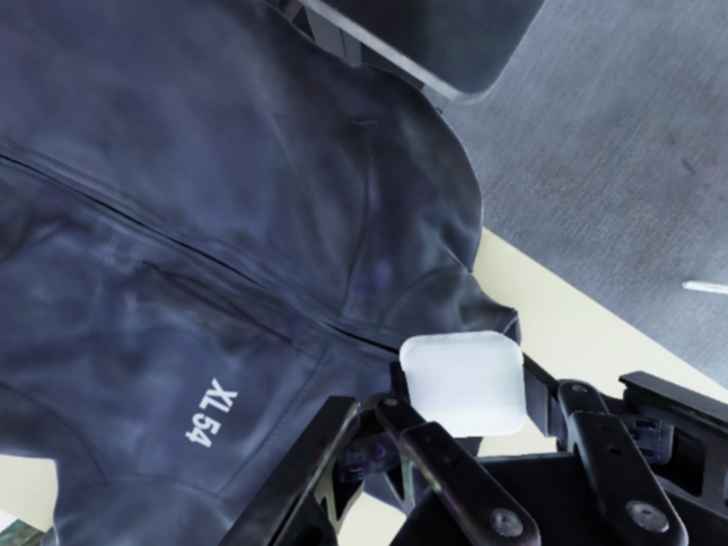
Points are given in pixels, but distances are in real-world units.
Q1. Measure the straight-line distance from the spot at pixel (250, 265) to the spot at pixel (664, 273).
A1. 119 cm.

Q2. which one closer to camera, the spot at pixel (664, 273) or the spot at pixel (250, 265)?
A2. The spot at pixel (250, 265).

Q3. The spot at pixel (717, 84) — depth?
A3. 88 cm.

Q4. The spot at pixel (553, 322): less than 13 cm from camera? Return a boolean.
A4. False

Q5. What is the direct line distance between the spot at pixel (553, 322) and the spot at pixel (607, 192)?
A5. 89 cm.

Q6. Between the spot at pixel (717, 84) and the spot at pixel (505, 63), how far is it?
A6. 116 cm.

